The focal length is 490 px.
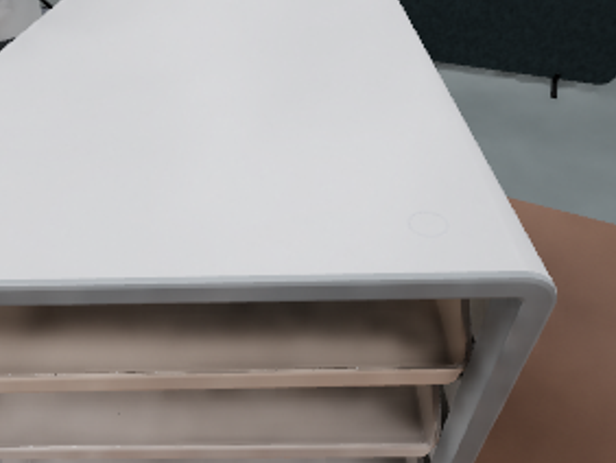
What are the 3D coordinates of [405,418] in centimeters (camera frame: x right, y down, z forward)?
(5.1, 10.2, 26.3)

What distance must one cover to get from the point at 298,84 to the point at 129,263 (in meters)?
0.143

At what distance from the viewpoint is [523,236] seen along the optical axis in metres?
0.169

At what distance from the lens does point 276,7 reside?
0.354 meters

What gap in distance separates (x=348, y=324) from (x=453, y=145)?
93 millimetres

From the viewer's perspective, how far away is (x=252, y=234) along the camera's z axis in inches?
6.62

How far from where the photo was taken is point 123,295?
154 millimetres

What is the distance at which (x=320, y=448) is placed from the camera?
0.797 ft

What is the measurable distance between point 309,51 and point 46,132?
0.151m

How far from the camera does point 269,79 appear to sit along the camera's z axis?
263 mm

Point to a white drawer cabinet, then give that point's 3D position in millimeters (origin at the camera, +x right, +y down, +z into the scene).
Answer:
[158,252], at (-51, 7, 162)

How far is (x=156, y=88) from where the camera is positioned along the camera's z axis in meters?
0.258

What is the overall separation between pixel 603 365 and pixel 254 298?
44.8cm

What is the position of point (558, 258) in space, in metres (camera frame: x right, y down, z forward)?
(0.288, 0.033, 0.579)

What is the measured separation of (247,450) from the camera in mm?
244
